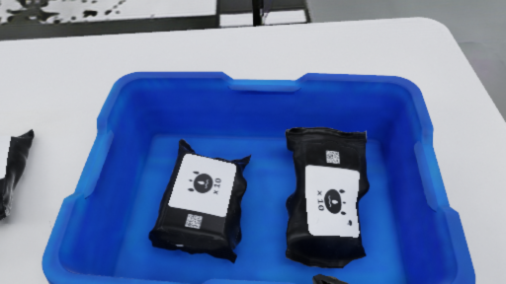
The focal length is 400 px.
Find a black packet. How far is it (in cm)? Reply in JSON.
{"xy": [317, 238], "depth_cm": 35.7}
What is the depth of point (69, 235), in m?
0.32
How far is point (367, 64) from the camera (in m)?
0.56
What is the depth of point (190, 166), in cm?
39.9
